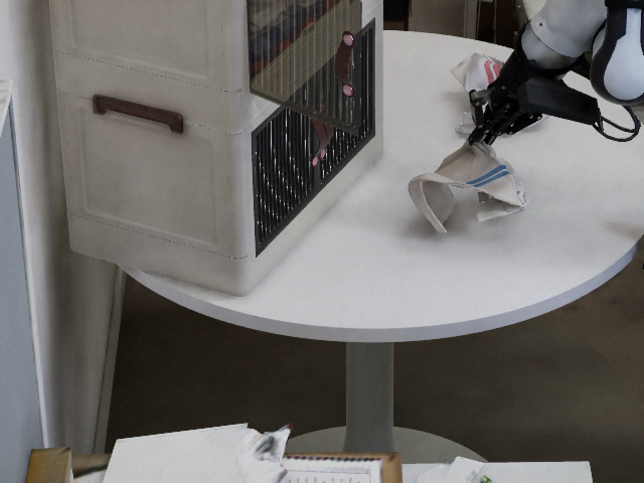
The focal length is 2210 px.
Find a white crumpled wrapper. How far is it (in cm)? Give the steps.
Location: (261, 448)
Edges: (239, 453), (283, 453)
Span in pixels = 283 - 239 = 44 px
Physical span ≈ 5.4 cm
Distance from the camera = focal length · physical span / span in pixels = 2210 · 5.4 / 44 = 271.2 cm
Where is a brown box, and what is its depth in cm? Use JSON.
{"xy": [391, 466], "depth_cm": 269.6}
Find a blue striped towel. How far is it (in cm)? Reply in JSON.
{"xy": [492, 181], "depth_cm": 322.6}
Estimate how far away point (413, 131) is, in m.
3.549
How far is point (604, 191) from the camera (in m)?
3.386
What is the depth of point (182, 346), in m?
4.314
